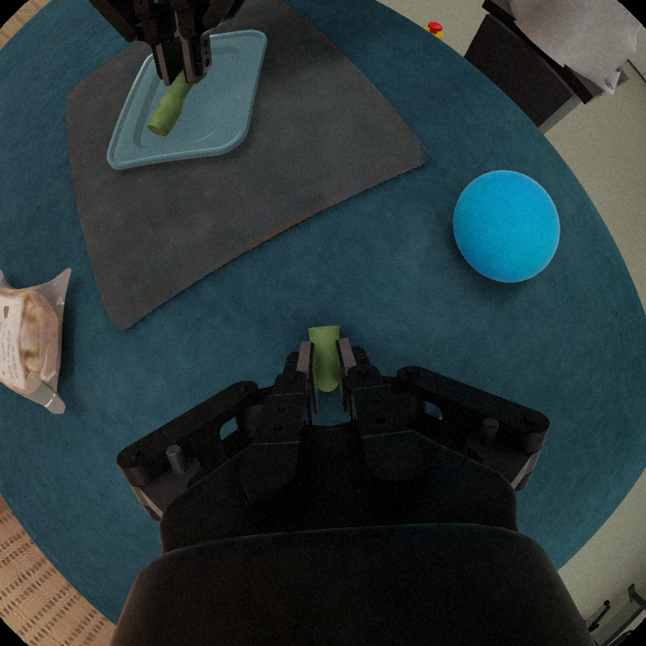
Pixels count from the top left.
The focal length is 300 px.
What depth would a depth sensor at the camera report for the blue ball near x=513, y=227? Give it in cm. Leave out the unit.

11.6

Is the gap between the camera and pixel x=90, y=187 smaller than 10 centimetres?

no

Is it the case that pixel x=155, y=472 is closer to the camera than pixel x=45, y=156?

yes

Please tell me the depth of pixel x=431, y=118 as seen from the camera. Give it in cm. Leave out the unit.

17.5

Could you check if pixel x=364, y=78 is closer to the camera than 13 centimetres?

no

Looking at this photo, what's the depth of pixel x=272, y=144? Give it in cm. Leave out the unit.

17.3

